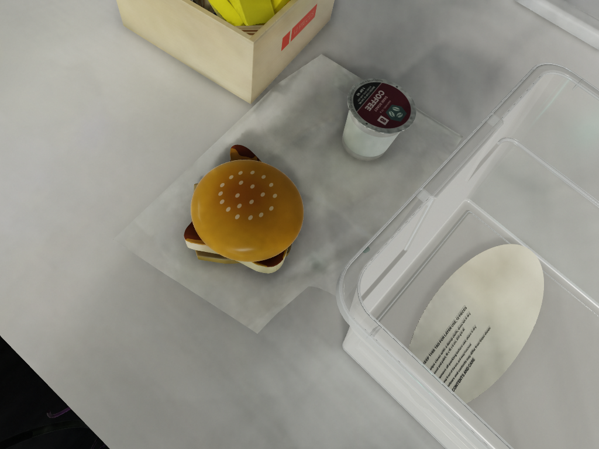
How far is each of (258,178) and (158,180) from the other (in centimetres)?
8.1

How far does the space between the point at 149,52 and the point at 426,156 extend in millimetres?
245

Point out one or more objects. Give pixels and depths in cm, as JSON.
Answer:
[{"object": "wooden crate", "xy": [244, 56], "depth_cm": 29.2}, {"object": "toy burger bun", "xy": [251, 216], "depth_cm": 24.7}, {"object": "coffee pod", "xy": [370, 105], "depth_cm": 28.8}]

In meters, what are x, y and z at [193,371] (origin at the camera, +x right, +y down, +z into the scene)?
(-0.063, 0.088, 0.243)

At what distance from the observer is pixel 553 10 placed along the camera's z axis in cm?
43.1

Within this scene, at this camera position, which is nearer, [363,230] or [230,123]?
[363,230]

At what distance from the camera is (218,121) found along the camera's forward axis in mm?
321

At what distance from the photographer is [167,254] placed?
0.27 meters

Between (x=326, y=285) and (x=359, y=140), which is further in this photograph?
(x=359, y=140)

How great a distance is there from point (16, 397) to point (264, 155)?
4.034 ft

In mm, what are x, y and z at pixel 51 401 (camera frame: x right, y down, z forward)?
(-690, 492, 1132)

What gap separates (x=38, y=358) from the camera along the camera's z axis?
0.23m

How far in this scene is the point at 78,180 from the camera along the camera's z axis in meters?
0.28

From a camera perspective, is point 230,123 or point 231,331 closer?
point 231,331

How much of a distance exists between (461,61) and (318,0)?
153 mm

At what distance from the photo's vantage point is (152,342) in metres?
0.25

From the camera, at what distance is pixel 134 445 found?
22.3cm

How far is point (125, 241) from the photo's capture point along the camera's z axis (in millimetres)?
268
